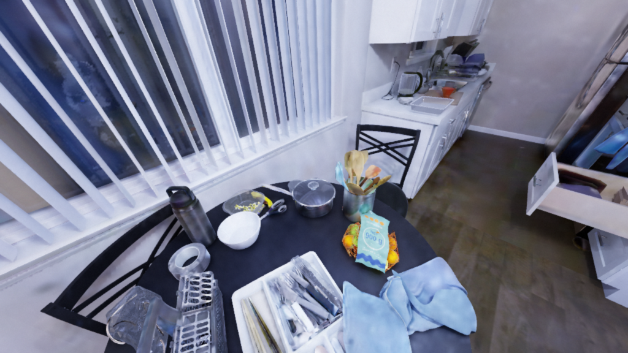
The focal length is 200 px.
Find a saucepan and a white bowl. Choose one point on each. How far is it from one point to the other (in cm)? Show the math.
Saucepan: pixel (311, 214), depth ≈ 86.6 cm
White bowl: pixel (246, 227), depth ≈ 84.6 cm
Gap across the image ≈ 28.6 cm
Depth gap = 86.6 − 84.6 = 2.0 cm
Total distance = √(gap across the image² + depth gap²) = √(28.6² + 2.0²) = 28.7 cm
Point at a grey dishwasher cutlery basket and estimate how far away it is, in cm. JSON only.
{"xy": [200, 321], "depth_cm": 46.3}
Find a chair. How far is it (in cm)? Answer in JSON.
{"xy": [393, 200], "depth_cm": 134.9}
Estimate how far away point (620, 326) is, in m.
1.102
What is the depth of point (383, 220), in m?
0.783
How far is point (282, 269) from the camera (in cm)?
65.0
